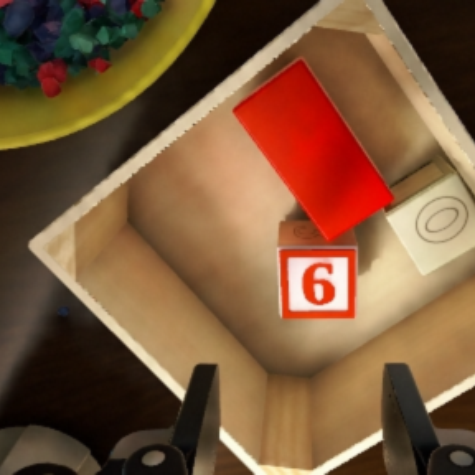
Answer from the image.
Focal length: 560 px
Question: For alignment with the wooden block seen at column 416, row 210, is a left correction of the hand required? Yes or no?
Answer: no

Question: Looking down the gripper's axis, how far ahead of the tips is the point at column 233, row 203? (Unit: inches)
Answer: ~3.5 in

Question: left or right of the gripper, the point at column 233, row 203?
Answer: left

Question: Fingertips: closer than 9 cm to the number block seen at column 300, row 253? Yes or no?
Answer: yes

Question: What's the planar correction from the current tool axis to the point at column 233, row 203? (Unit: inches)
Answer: 1.1 in left, 1.4 in up

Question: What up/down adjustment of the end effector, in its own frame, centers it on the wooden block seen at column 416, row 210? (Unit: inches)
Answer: 1.6 in up

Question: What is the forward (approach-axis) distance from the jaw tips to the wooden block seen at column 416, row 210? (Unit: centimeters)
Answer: ~5.9 cm

